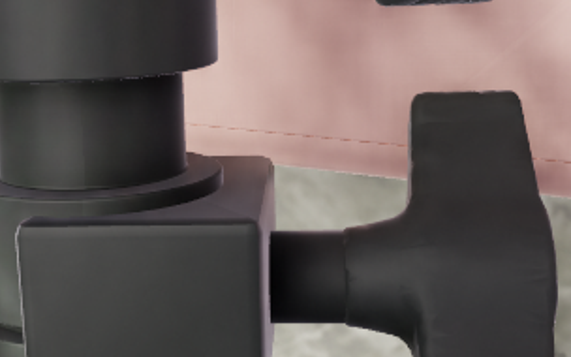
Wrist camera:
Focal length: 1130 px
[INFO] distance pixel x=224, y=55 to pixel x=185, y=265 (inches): 2.2
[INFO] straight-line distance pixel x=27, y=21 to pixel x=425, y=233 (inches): 1.4
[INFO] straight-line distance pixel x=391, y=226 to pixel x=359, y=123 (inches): 1.6
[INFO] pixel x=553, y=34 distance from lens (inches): 4.8
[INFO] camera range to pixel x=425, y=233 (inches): 3.6
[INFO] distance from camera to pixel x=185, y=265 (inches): 3.3
